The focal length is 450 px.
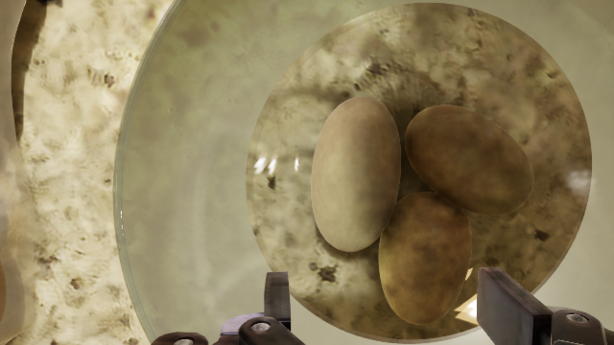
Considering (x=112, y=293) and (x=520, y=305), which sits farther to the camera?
(x=112, y=293)

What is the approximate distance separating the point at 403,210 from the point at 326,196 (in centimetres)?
4.7

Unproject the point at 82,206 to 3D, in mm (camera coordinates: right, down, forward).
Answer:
(-143, 22, 287)

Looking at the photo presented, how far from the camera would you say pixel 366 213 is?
0.238 metres

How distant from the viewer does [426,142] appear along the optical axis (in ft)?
0.790

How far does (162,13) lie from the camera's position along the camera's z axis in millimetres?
267

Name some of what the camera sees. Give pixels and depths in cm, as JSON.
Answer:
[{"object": "brown potato", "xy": [431, 262], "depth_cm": 24.1}]

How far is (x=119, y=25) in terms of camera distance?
10.52 inches

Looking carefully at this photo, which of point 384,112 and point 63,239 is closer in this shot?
point 384,112

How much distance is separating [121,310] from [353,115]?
203mm

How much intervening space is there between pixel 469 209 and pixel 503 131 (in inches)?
1.83

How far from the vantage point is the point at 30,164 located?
281 millimetres

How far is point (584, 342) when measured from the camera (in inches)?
4.18

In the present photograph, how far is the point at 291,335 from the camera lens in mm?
110

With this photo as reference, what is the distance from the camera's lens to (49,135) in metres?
0.278

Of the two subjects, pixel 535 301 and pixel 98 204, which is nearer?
pixel 535 301

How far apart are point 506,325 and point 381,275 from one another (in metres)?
0.122

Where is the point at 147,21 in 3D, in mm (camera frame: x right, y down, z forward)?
(-95, -90, 267)
